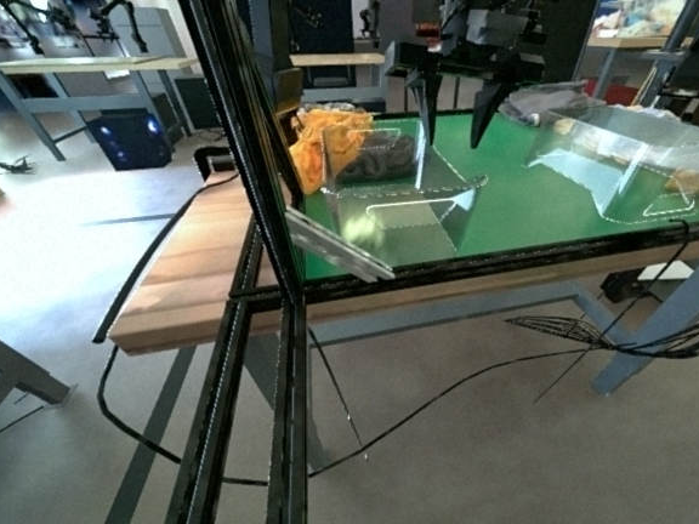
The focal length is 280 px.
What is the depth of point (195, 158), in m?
0.561
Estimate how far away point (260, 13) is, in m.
0.386
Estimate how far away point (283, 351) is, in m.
0.231
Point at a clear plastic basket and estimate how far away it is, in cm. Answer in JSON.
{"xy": [365, 189], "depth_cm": 49.1}
